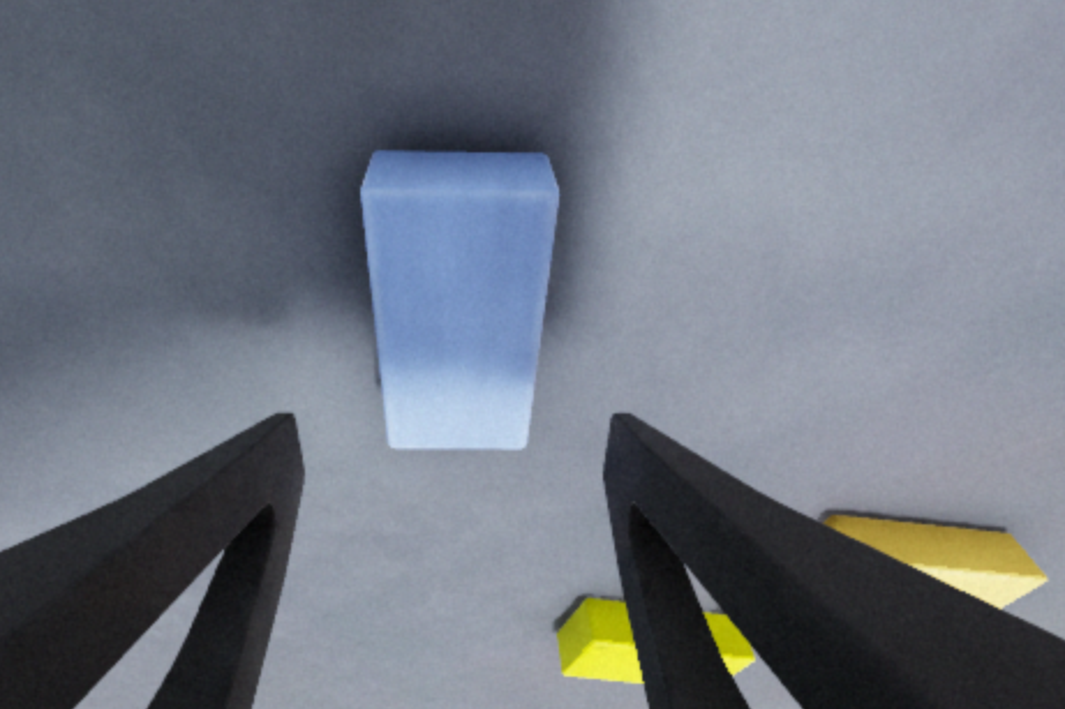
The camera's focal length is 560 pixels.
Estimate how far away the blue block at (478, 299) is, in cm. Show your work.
True span ≈ 3.0 cm
Opposite edges: (372, 299), (544, 299)
Apparent span = 544 - 372 = 172 px
Distance from the camera = focal length * true span / apparent span = 560 * 3.0 / 172 = 9.8 cm
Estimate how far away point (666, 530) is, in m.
0.067
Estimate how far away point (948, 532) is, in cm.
16.5
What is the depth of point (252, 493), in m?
0.073
